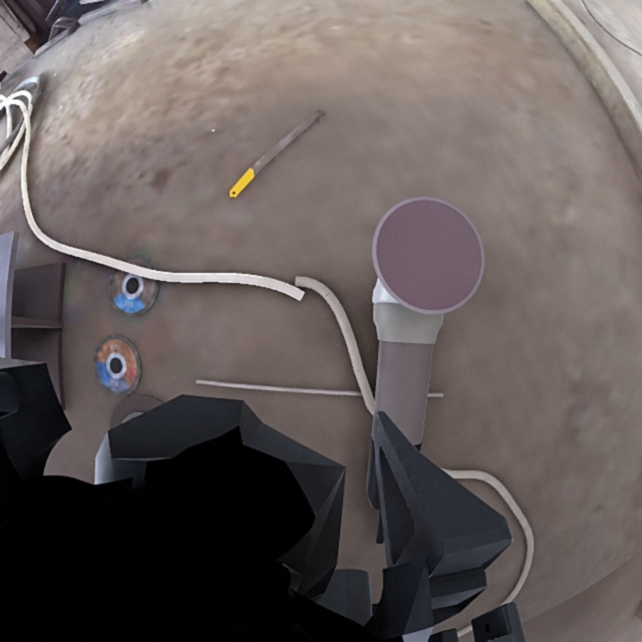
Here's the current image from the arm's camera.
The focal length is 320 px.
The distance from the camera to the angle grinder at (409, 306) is 232 millimetres.
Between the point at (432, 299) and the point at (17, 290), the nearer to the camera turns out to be the point at (432, 299).
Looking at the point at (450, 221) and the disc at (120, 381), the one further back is the disc at (120, 381).
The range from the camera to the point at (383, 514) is 110 millimetres.
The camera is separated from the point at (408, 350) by 277 millimetres.
